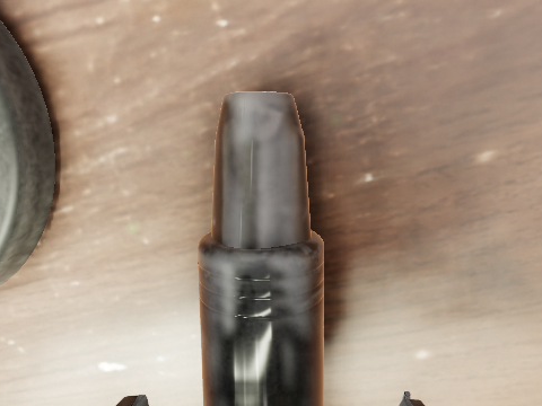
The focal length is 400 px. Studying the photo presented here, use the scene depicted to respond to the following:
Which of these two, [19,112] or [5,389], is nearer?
[19,112]

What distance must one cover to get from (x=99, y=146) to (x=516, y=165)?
0.383ft

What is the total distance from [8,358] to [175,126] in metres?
0.106

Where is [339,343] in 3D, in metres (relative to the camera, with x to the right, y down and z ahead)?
(0.021, 0.043, 0.122)

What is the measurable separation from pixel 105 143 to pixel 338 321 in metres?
0.088

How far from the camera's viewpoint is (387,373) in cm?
12.2

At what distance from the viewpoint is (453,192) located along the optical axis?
10.8 cm

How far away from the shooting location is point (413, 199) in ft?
0.360

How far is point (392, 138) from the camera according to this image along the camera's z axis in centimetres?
10.7

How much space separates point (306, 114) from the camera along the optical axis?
109mm

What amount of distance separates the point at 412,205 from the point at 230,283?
0.055 m

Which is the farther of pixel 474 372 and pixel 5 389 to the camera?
pixel 5 389

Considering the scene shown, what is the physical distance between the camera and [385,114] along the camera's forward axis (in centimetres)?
10.6

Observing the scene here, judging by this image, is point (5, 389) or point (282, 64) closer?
point (282, 64)

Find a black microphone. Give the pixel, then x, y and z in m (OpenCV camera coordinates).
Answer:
(263, 320), at (-0.002, 0.026, 0.088)

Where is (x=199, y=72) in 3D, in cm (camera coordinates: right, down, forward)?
(-2.0, -3.6, 11.1)

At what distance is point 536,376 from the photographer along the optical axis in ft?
0.379

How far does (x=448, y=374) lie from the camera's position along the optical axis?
0.392 ft
